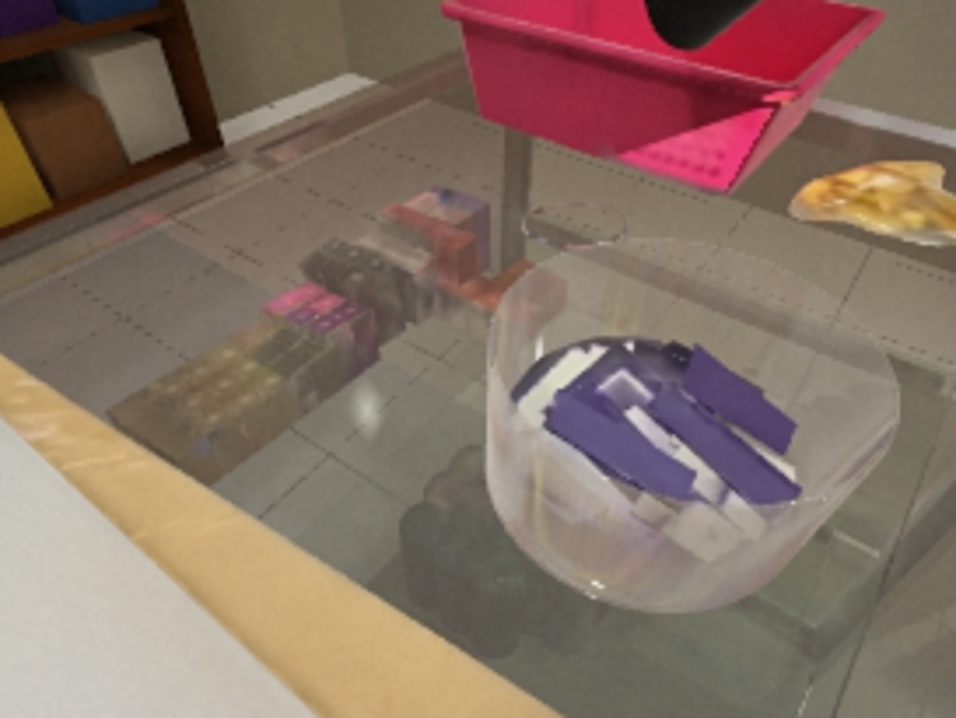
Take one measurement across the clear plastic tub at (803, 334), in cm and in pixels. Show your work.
Physical span ≈ 12.2 cm
Opposite edges: (487, 425), (899, 425)
Span in pixels = 899 − 487 = 412 px
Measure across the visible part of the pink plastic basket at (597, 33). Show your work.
Physical span ≈ 24.2 cm
Opposite edges: (462, 40), (811, 105)
Span in pixels = √((811 − 462)² + (105 − 40)²) = 355 px
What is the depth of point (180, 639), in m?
0.211
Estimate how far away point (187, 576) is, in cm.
23.0
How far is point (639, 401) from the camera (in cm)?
25.6
